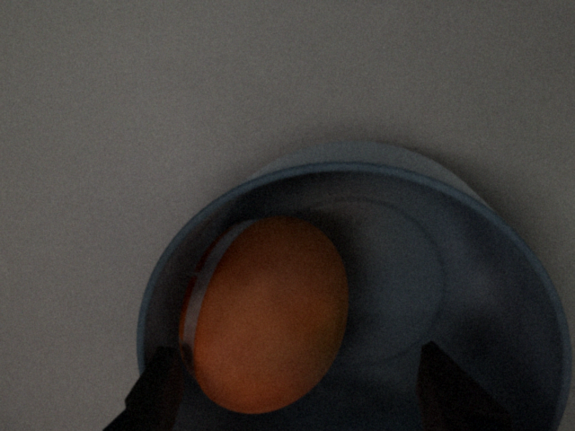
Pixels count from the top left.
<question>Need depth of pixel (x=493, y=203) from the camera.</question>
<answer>Its depth is about 18.5 centimeters.</answer>
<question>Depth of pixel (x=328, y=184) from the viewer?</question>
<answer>I'd estimate 18.9 centimeters.</answer>
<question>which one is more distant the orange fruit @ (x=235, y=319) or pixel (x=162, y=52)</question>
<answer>I'd go with pixel (x=162, y=52).</answer>
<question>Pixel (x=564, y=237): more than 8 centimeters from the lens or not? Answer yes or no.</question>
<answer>yes</answer>
